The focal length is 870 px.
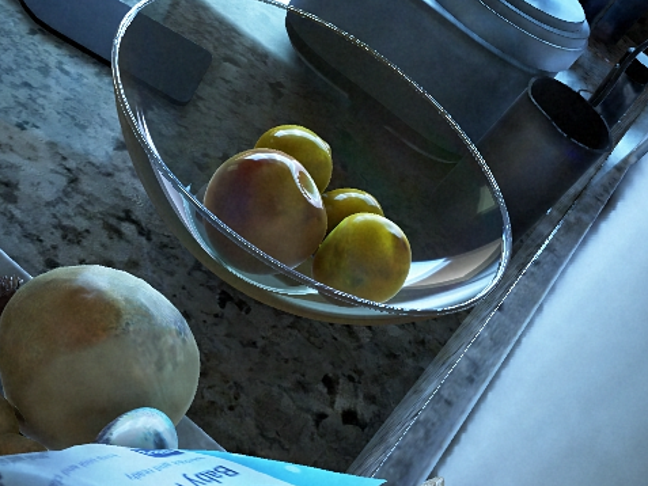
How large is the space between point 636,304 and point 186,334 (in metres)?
0.200

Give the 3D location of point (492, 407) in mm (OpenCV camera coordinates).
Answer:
(84, 82, 434)

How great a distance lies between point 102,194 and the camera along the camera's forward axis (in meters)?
0.580

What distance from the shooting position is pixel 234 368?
53.7cm

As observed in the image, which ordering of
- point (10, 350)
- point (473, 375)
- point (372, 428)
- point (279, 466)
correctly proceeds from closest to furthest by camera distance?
point (279, 466), point (10, 350), point (473, 375), point (372, 428)

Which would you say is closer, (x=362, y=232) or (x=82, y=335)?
(x=82, y=335)

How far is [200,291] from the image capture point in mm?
567

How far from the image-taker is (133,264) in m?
0.552

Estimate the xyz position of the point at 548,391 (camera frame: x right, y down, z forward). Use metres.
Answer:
(0.091, 0.061, 0.357)

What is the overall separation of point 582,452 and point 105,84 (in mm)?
508

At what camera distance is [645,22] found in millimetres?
1470

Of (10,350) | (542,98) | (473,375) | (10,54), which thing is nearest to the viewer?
(10,350)

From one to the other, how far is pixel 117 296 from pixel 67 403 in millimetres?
52

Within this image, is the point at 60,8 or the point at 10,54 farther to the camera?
the point at 60,8

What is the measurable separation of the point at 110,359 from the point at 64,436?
41 millimetres

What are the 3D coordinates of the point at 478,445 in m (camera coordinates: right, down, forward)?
(0.069, 0.090, 0.388)

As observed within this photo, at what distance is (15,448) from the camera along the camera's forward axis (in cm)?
36.6

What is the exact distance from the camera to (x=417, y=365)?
24.85 inches

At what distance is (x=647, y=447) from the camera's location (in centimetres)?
21.4

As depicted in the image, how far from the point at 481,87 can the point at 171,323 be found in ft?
1.509

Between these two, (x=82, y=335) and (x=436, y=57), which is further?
(x=436, y=57)

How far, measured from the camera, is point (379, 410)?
57.9 centimetres

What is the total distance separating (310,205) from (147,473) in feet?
0.900
